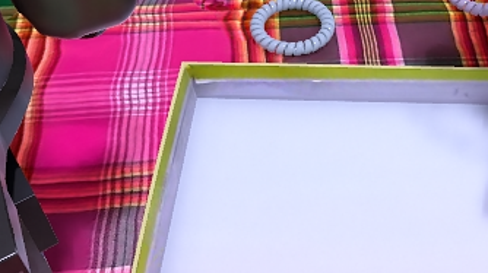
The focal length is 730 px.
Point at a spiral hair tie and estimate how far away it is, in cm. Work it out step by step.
Pixel: (304, 3)
Endpoints: (250, 25), (334, 25)
Size in the image = 334 - 250 = 84 px
True size: about 5.6 cm
Distance from the camera = focal length * true size / size in the image = 730 * 5.6 / 84 = 48.7 cm
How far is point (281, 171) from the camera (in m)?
0.41
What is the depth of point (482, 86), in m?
0.43
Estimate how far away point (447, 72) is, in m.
0.42
